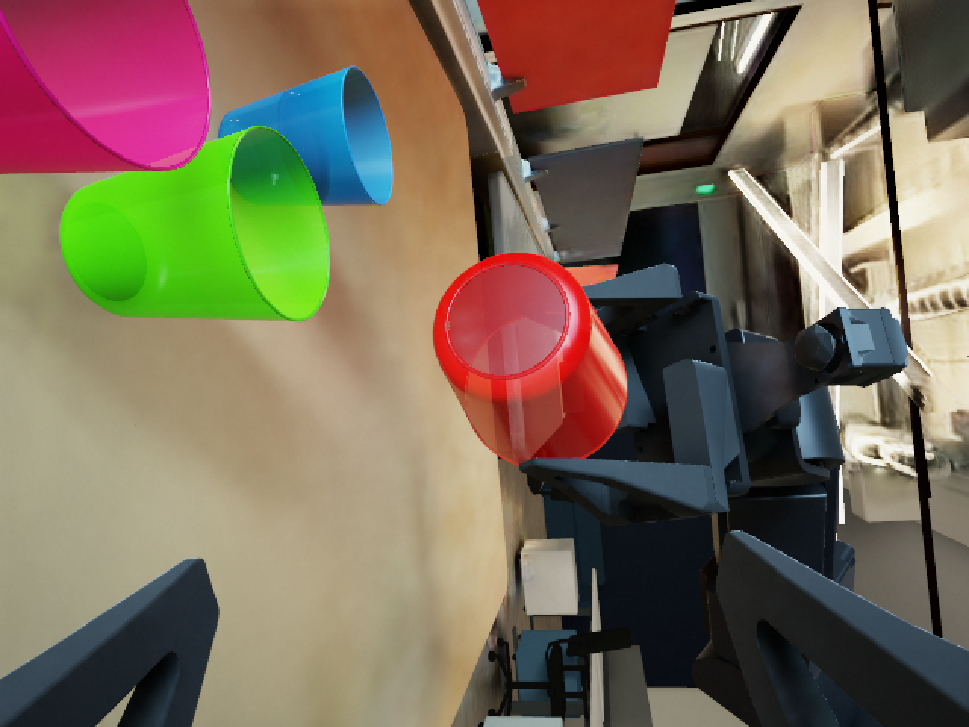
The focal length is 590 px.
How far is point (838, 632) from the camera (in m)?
0.075
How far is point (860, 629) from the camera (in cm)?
7.1
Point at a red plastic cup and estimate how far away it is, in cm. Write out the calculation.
Pixel: (532, 364)
Endpoints: (457, 399), (602, 322)
Span in the image = sqrt((602 - 457)^2 + (399 - 322)^2) = 164 px
Real span: about 5.9 cm
Distance from the camera = focal length * real span / span in the image = 590 * 5.9 / 164 = 21.2 cm
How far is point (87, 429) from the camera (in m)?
0.236
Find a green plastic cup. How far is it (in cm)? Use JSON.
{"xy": [190, 255], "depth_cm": 21.0}
